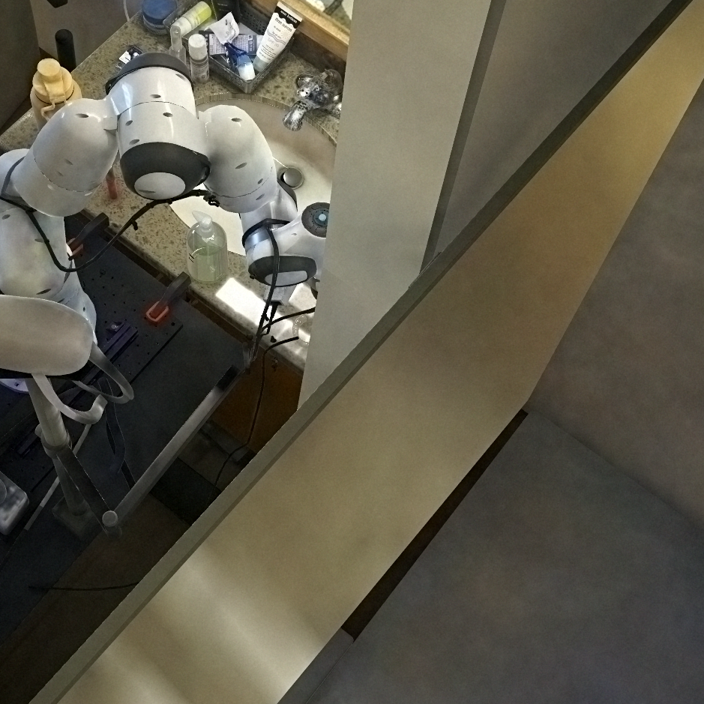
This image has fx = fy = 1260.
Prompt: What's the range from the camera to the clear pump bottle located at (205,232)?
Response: roughly 7.4 ft

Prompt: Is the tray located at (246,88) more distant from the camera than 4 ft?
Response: yes

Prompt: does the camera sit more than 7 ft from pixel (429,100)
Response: no

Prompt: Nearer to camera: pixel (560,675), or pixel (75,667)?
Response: pixel (75,667)

